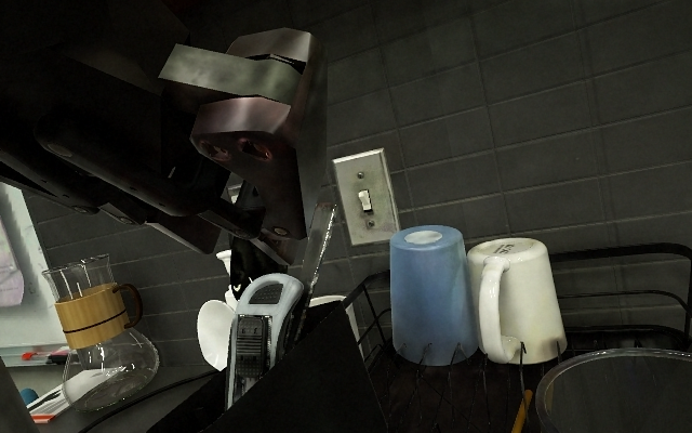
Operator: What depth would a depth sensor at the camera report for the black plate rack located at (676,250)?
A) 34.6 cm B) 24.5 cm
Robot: A)
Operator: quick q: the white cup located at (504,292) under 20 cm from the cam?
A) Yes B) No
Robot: B)
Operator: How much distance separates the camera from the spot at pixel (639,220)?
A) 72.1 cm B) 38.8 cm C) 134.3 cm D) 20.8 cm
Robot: B)
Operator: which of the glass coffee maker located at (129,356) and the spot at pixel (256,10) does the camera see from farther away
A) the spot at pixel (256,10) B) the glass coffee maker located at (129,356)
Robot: B)
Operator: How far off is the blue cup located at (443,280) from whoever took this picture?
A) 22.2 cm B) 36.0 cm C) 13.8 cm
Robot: B)
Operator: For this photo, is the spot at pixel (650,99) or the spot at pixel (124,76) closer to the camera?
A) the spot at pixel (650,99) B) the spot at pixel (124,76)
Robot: B)
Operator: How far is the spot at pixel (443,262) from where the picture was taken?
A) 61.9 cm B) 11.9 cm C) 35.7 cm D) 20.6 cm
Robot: C)
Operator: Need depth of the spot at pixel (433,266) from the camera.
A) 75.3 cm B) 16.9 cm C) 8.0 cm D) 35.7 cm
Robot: D)
